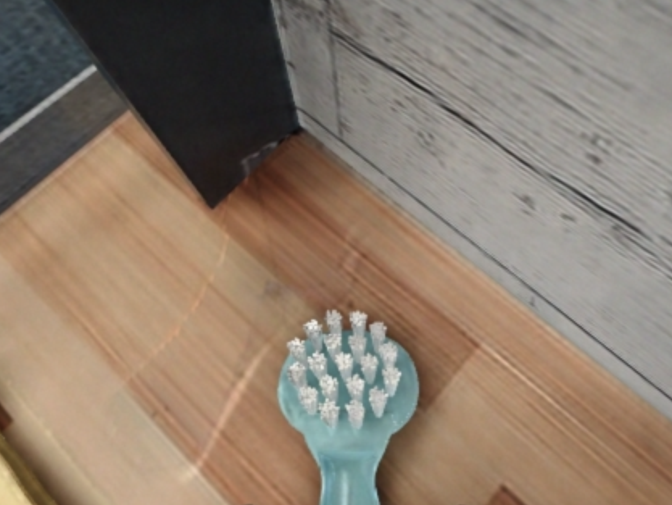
The surface at (326, 444) lies at roughly thirteen centimetres from the camera.
The camera sees the blue brush at pixel (340, 425) at a depth of thirteen centimetres.
Looking through the camera, the surface at (371, 425) is about thirteen centimetres away.
The surface at (327, 409) is at a depth of twelve centimetres.
